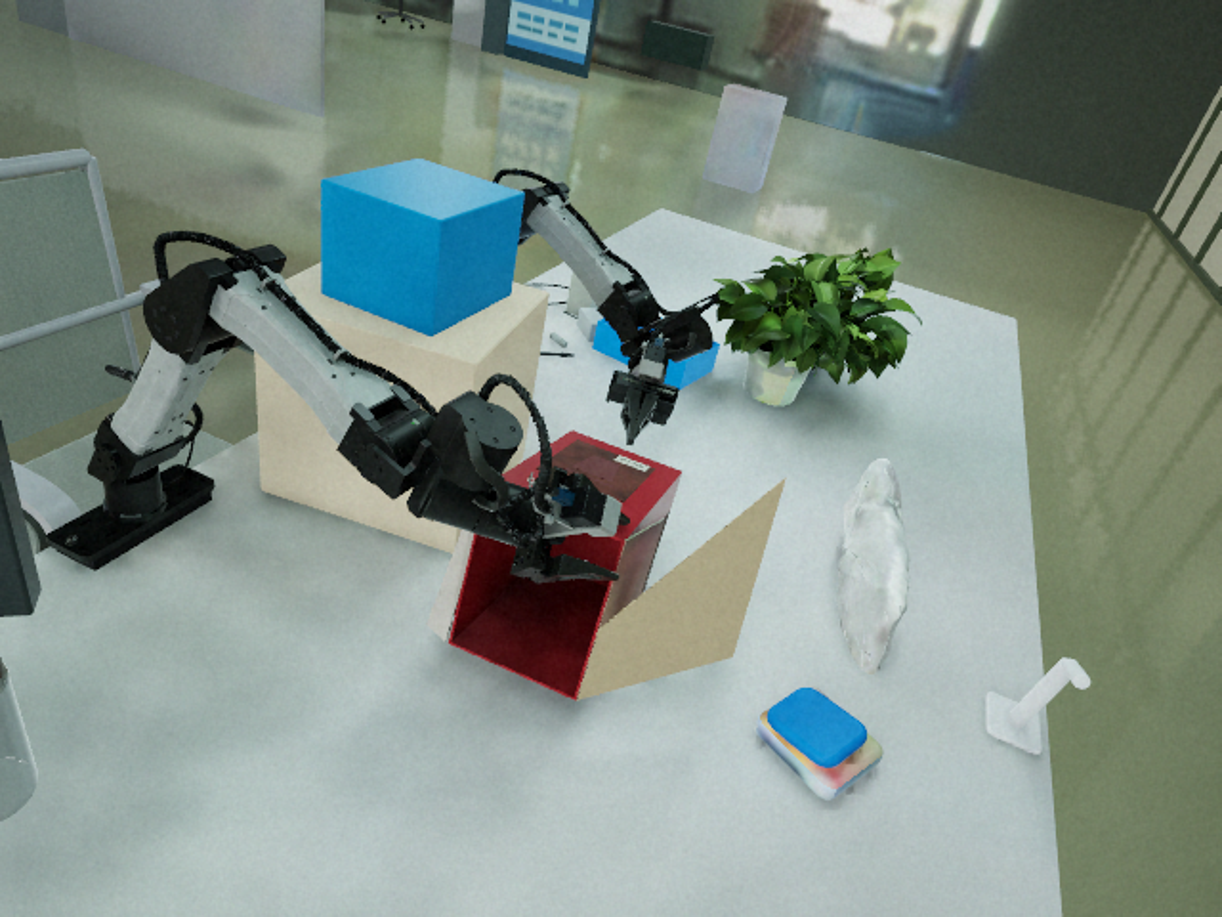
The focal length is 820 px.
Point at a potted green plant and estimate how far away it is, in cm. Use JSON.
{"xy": [789, 327], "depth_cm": 155.5}
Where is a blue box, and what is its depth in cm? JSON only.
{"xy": [428, 243], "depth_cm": 95.3}
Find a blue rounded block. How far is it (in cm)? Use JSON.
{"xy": [821, 747], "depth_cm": 90.7}
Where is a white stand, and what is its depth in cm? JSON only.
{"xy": [1014, 719], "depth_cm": 104.2}
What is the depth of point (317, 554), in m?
1.080
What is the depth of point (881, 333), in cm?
157.6
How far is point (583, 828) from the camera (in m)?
0.825
